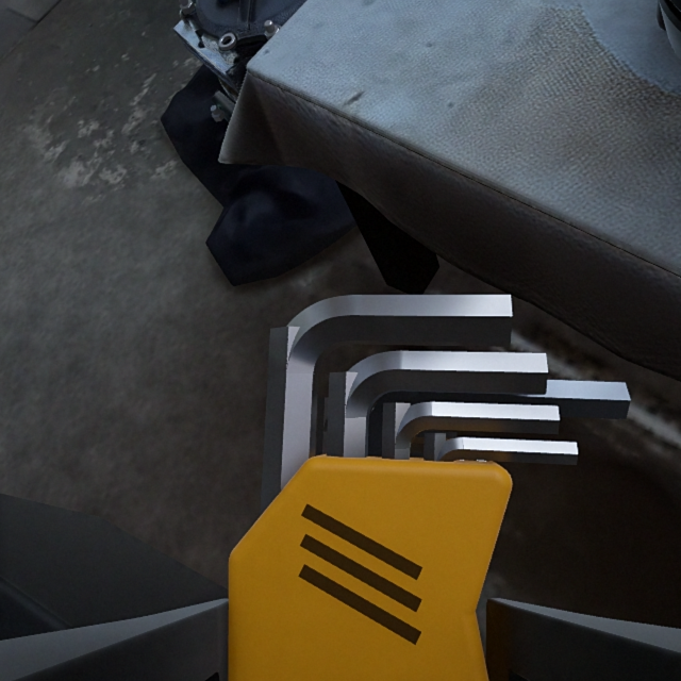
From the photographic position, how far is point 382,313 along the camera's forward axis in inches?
4.19

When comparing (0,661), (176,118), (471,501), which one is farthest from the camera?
(176,118)

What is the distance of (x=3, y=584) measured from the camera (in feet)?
0.73

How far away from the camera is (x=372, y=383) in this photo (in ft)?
0.35

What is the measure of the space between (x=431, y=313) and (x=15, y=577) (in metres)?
0.22

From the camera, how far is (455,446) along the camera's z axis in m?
0.10

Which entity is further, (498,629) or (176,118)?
(176,118)

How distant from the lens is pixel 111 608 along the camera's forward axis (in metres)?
0.25

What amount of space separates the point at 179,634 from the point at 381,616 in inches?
1.39

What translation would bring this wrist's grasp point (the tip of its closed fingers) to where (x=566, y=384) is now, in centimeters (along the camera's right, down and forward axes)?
(3.9, -4.7, 0.2)

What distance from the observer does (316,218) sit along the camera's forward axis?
1.727 feet

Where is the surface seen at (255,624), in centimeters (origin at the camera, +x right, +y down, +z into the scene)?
(-1.4, 4.8, 10.0)

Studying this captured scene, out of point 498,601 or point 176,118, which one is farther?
point 176,118

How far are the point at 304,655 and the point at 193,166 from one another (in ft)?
2.02

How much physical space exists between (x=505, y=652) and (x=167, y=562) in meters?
0.36

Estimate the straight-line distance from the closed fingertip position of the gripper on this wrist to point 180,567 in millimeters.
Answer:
335

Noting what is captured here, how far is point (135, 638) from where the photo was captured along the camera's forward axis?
0.06 meters

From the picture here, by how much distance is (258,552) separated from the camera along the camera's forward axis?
0.334ft

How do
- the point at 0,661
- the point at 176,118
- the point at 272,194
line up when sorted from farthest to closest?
the point at 176,118, the point at 272,194, the point at 0,661

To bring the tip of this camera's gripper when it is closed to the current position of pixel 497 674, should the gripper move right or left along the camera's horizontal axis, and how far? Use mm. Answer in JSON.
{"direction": "right", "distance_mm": 23}

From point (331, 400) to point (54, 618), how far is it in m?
0.17

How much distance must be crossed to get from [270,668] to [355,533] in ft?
0.09

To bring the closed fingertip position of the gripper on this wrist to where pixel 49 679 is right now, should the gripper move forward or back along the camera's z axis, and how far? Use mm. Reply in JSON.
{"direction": "back", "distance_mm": 65}

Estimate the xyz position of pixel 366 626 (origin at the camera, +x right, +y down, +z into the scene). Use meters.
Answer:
(0.004, 0.047, 0.097)

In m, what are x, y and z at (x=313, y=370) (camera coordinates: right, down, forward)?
(-0.005, 0.006, 0.109)

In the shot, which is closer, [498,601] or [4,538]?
[498,601]

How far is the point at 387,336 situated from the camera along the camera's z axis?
10.7 centimetres
